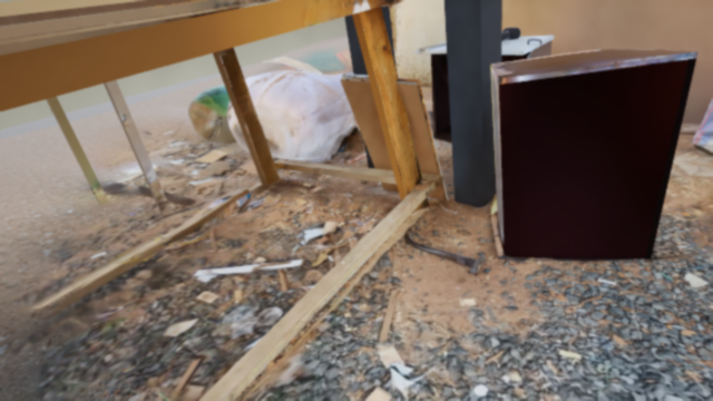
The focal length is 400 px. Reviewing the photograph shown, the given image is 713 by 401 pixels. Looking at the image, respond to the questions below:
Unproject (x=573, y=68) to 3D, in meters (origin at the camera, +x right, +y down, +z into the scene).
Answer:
(0.562, -0.342, 1.032)

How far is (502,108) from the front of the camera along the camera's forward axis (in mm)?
1104

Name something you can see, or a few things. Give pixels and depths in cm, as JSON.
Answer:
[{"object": "light wooden plank", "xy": [247, 373], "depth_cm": 96.7}, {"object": "pale curved strip", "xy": [299, 67], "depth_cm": 268.1}, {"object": "white cabinet panel", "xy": [528, 42], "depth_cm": 168.4}, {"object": "dark cabinet", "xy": [566, 203], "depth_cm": 119.8}]

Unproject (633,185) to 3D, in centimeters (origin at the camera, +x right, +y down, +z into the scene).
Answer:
(78.8, -4.3, 113.3)

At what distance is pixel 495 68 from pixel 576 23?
126.3 centimetres

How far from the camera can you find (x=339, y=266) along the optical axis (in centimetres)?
124.9

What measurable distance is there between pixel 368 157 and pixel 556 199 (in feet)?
3.34

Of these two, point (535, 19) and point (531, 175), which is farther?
point (535, 19)

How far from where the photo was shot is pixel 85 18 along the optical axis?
79.3cm

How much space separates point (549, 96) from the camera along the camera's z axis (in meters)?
1.06

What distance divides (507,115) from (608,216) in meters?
0.45

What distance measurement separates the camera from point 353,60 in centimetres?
181.7

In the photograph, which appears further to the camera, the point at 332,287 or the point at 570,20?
the point at 570,20

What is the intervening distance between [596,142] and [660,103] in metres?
0.17

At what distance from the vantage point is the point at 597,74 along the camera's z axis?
40.16 inches

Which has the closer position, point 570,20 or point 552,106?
point 552,106

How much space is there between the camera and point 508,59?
6.625 ft

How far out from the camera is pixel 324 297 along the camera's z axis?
1.15m
